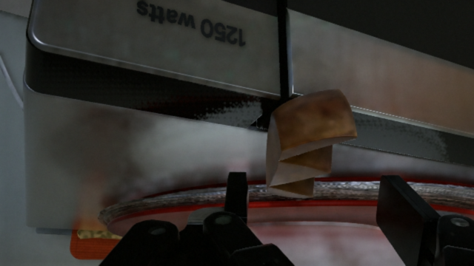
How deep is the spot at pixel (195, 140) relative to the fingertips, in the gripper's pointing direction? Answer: 1.2 inches
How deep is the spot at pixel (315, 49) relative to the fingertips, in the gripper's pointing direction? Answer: 0.5 inches
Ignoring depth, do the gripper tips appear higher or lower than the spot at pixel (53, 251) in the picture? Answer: Higher
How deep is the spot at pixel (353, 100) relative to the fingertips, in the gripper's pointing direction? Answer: 0.3 inches
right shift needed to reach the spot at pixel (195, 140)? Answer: Nope
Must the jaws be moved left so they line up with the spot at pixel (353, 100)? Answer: Nope
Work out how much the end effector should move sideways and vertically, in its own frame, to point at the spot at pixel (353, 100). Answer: 0.7 inches right, 1.5 inches up
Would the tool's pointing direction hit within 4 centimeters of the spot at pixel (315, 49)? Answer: Nope
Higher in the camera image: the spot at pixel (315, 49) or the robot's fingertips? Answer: The spot at pixel (315, 49)
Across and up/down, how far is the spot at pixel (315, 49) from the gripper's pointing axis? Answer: 0.1 inches right, 2.2 inches up
